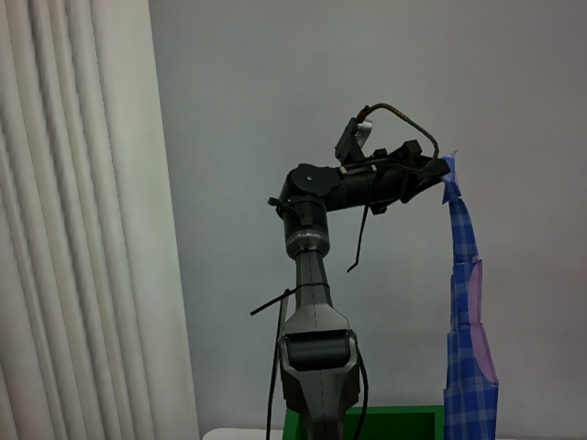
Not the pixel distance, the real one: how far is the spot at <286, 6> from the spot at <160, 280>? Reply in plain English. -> They're about 0.52 m apart.
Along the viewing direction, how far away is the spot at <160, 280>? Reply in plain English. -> Estimated at 2.85 m.
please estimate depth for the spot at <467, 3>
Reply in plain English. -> The spot at <467, 3> sits about 2.60 m away.
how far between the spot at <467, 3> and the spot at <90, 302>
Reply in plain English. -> That's roughly 0.78 m.
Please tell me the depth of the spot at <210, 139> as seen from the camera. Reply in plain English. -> It's about 2.78 m away.
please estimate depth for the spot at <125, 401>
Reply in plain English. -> It's 2.91 m away.
